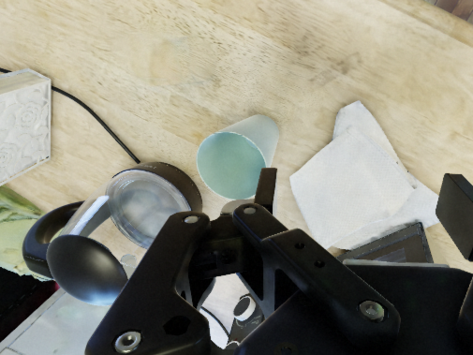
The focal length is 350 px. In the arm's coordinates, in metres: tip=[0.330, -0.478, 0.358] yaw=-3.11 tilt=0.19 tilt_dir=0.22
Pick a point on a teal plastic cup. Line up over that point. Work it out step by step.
Teal plastic cup: at (232, 158)
Spot straight below the gripper: (368, 68)
Offset right in the picture ≈ -0.168 m
Offset up in the picture ≈ -0.121 m
Picture right, in the arm's axes = (cos(yaw), sin(yaw)) = (cos(-3.11), sin(-3.11)) = (-1.000, -0.032)
Picture up, in the arm's axes = (-sin(yaw), cos(yaw)) = (0.032, -1.000)
Move = offset right × picture right + offset up × picture up = -0.168 × (-1.000, -0.032) + (-0.121) × (0.032, -1.000) = (0.164, 0.126) m
Target = tip + move = (0.330, -0.478) + (0.164, 0.126) = (0.494, -0.352) m
Distance to move = √(0.164² + 0.126²) = 0.207 m
Lined up before the move (within 0.02 m)? 0.207 ≥ 0.02, so no
